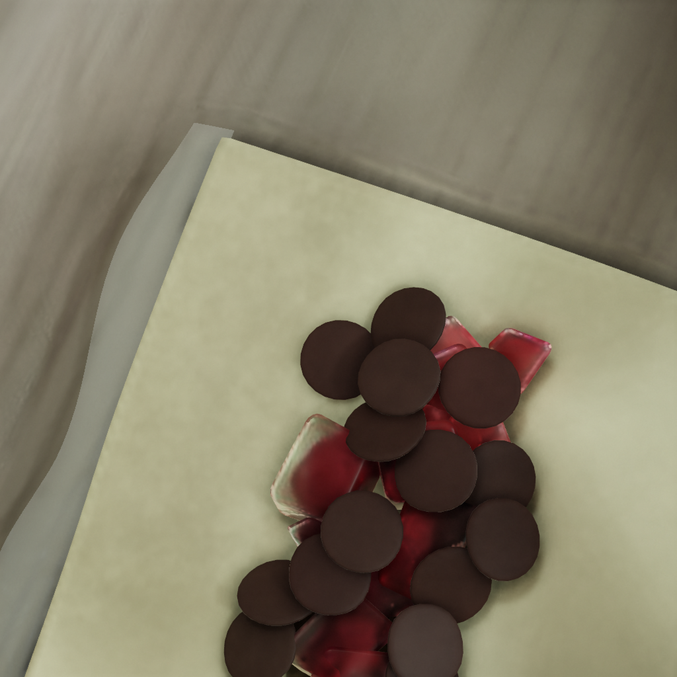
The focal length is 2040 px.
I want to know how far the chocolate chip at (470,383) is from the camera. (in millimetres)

545 mm

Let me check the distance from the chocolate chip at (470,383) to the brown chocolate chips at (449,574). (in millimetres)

51 mm

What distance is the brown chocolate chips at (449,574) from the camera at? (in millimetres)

536 mm

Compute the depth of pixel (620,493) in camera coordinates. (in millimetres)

555 mm

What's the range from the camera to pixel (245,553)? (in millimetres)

550 mm

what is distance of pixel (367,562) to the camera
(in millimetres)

534 mm

